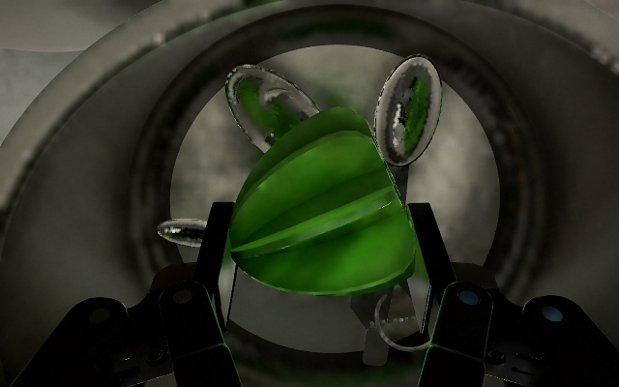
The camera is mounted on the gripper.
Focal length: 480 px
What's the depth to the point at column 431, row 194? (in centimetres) Maybe 19.3 cm.
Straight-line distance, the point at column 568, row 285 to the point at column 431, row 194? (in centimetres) About 5.8 cm apart.
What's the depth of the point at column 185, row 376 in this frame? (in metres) Estimated at 0.094 m.
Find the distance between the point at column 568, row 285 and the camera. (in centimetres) Somewhere near 16.7 cm.
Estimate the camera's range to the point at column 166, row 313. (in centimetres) Somewhere near 11.3 cm.
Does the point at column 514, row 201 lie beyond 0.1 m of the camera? yes
